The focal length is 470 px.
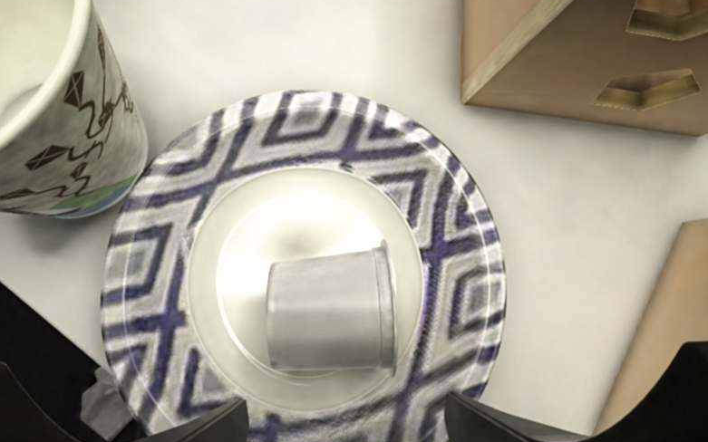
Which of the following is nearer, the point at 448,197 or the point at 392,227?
the point at 448,197

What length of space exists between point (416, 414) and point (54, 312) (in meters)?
0.149

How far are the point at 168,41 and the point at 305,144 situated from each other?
0.088 m

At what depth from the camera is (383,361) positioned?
0.175 m

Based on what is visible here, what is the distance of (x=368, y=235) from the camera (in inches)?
8.65

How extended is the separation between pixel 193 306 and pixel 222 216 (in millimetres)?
39

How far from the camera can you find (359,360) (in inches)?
6.87

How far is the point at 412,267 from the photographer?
0.216m

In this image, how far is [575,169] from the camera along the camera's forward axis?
246 mm

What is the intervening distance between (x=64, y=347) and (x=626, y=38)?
0.918m

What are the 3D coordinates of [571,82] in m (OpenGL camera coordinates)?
(0.097, 0.062, -0.207)

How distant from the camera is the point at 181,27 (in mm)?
219

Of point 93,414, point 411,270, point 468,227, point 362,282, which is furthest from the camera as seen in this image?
point 93,414

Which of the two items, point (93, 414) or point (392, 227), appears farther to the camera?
point (93, 414)

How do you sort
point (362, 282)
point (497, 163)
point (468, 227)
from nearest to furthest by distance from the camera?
point (362, 282)
point (468, 227)
point (497, 163)

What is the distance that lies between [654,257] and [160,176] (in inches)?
9.40

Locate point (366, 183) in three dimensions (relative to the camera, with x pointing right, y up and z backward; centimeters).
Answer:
(0.6, 1.8, -21.4)

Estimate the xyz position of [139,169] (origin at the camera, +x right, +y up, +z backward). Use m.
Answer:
(-0.092, 0.022, -0.200)

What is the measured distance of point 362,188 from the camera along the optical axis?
0.712 ft

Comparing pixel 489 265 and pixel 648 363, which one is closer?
pixel 489 265

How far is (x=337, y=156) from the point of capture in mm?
205

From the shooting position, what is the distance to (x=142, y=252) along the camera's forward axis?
17.0 centimetres

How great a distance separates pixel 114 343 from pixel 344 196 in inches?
4.27
